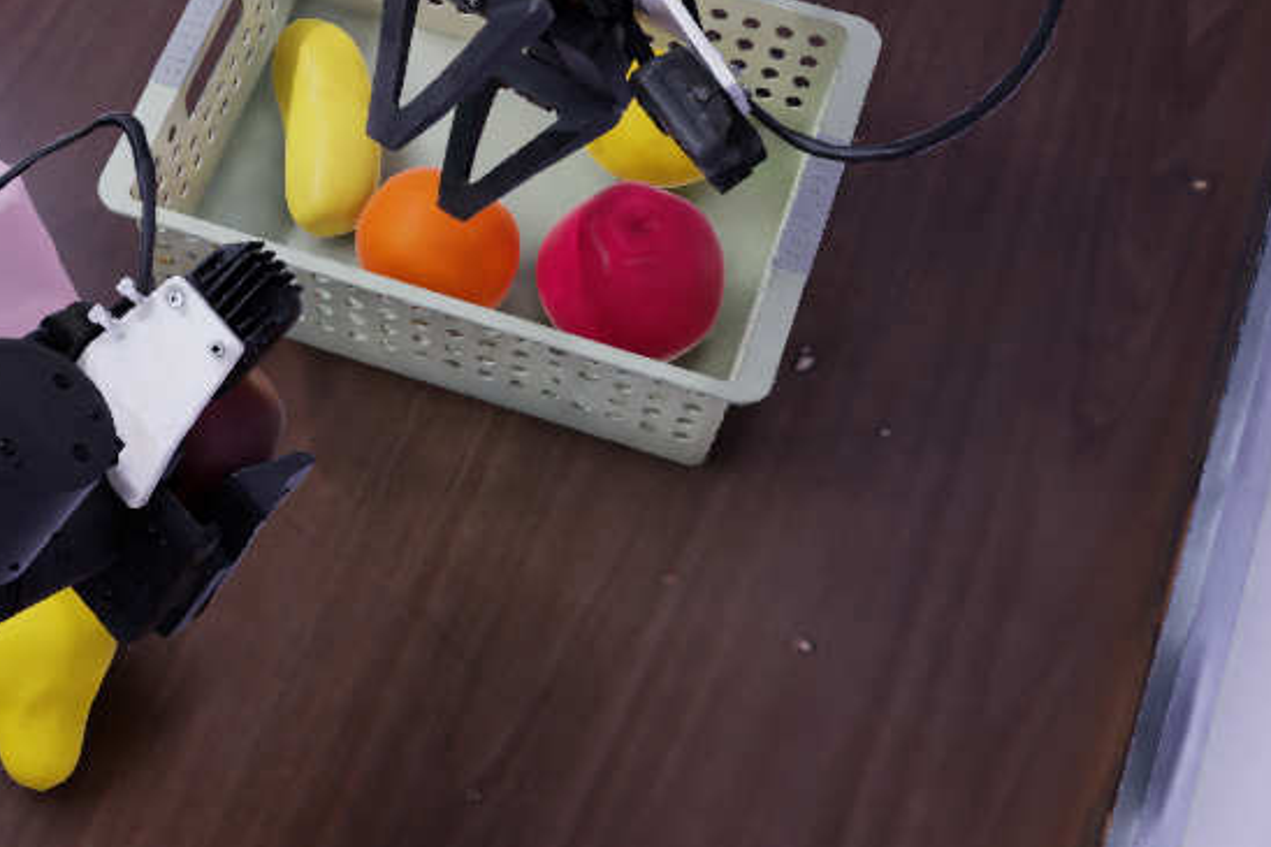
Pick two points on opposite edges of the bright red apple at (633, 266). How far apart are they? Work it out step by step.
Actual size ≈ 8.1 cm
Endpoints: (544, 239), (723, 294)
Size in the image = √((723 − 544)² + (294 − 239)²) = 187 px
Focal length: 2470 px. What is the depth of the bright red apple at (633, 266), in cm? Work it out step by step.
Distance = focal length × actual size / size in the image = 2470 × 8.1 / 187 = 107.0 cm
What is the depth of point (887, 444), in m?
1.08
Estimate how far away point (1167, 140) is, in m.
1.17
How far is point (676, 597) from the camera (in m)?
1.05
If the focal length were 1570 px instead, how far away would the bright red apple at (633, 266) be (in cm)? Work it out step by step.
Distance = focal length × actual size / size in the image = 1570 × 8.1 / 187 = 68.0 cm
